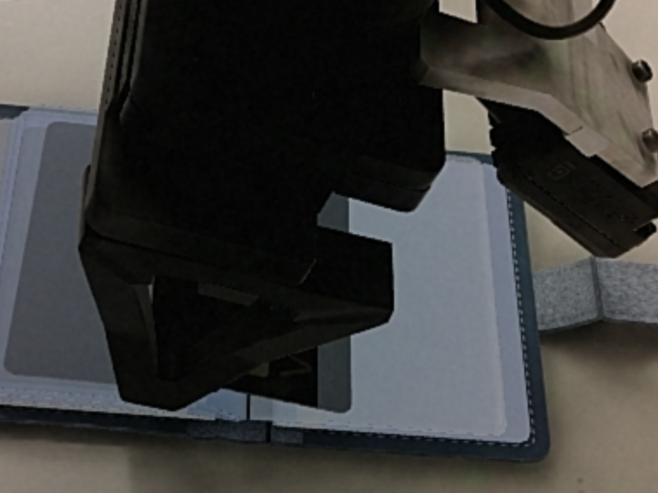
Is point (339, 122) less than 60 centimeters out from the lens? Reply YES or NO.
YES.
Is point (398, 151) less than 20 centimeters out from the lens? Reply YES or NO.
NO.
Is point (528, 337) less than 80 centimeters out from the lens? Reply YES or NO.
YES.
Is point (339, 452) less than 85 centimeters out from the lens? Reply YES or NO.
YES.
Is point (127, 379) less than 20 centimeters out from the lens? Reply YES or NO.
NO.
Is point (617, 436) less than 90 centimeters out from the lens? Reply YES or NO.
YES.
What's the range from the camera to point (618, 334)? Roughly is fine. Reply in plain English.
44 centimeters.
